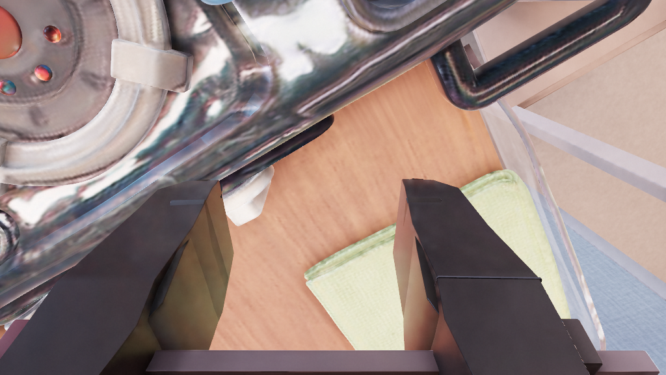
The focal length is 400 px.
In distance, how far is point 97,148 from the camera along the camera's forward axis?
11.0 centimetres

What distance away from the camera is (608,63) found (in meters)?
0.93

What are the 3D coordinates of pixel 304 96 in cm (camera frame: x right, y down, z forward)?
(-0.8, -2.5, 11.2)

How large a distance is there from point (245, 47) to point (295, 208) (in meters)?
0.08

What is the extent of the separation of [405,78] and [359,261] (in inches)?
3.19

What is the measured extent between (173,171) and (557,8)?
77.3 centimetres

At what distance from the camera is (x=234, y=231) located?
0.582 ft

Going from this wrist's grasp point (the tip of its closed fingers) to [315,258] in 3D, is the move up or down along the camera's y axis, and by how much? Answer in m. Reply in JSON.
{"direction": "down", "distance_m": 0.028}

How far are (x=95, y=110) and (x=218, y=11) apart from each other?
0.138 feet

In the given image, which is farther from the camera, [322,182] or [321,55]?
[322,182]

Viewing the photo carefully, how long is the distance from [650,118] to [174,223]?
124.0cm

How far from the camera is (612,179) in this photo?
1.06 metres

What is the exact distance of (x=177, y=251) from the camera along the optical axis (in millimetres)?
65

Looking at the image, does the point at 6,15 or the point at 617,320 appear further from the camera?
the point at 617,320

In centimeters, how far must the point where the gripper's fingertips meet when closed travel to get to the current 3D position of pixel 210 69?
5.1

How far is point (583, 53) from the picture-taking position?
72.5cm

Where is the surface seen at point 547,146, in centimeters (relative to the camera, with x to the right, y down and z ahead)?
(52.6, -10.1, 99.2)

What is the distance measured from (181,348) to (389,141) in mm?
123

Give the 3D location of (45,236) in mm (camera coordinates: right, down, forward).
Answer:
(-88, 15, 124)

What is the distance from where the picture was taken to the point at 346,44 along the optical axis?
4.26 inches

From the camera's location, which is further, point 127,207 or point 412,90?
point 412,90

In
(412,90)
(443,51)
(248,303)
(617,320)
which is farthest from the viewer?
(617,320)

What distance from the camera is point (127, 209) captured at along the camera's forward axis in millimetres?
120

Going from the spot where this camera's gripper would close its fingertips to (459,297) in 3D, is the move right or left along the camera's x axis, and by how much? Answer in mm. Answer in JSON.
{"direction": "right", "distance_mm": 23}

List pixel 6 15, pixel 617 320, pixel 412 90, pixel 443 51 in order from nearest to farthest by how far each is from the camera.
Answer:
pixel 6 15
pixel 443 51
pixel 412 90
pixel 617 320

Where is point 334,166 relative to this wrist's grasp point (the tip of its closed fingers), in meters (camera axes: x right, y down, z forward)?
(0.006, -0.014, 0.079)

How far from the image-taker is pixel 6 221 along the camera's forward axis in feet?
0.39
